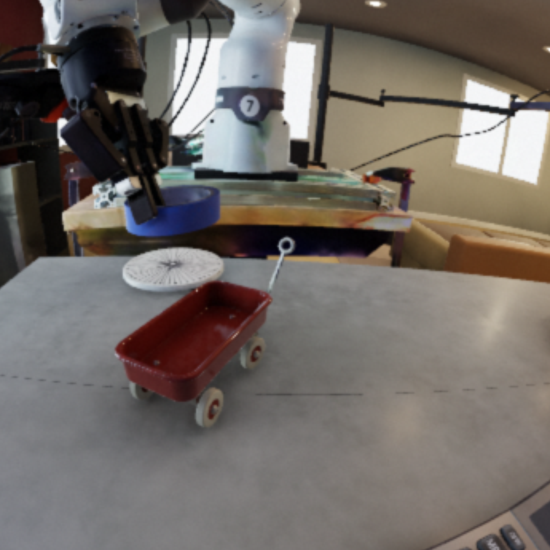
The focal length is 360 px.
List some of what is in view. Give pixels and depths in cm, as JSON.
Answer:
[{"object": "blue tape roll", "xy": [195, 209], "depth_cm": 30.2}, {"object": "white round coaster", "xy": [149, 275], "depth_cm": 33.2}, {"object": "red wagon", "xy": [219, 332], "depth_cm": 21.3}, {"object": "tall gray box", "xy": [13, 204], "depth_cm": 135.4}]

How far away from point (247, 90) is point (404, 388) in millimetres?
494

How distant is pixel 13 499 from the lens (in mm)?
113

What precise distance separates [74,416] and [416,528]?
0.605ft

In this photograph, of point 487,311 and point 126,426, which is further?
point 487,311

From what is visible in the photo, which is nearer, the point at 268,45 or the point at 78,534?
the point at 78,534

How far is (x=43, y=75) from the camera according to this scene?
255 mm

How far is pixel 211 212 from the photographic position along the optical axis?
318 millimetres

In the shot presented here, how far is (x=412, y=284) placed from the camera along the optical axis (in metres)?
0.371

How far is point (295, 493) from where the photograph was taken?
0.140 m

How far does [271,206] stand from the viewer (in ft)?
1.883

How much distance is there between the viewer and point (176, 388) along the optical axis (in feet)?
0.496

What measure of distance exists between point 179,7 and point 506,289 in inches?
20.09

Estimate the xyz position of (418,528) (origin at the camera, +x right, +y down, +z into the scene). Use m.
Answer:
(0.062, 0.108, 0.120)

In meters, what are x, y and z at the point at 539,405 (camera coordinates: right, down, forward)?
(0.186, 0.086, 0.193)

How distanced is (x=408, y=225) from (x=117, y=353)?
57.0 centimetres

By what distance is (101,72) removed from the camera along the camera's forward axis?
0.786 feet

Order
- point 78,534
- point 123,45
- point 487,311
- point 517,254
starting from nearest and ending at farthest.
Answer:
point 78,534 < point 123,45 < point 487,311 < point 517,254
